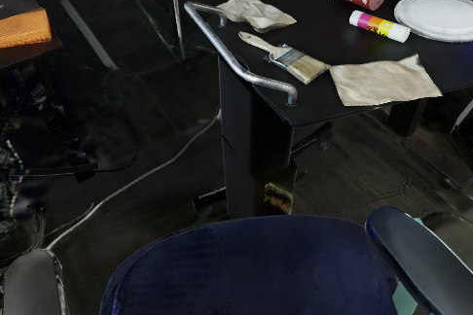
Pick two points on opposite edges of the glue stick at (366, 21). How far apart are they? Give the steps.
Physical span ≈ 8.5 cm
Edges: (350, 16), (390, 29)
Span in pixels = sqrt((390 - 350)^2 + (29 - 16)^2) = 42 px
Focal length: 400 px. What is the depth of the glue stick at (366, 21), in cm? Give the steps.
Distance = focal length * physical span / span in pixels = 400 * 8.5 / 42 = 81.0 cm
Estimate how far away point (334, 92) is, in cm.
70.6
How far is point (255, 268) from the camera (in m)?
0.691
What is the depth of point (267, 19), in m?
0.851
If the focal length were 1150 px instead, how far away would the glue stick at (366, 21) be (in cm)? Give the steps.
Distance = focal length * physical span / span in pixels = 1150 * 8.5 / 42 = 232.7 cm
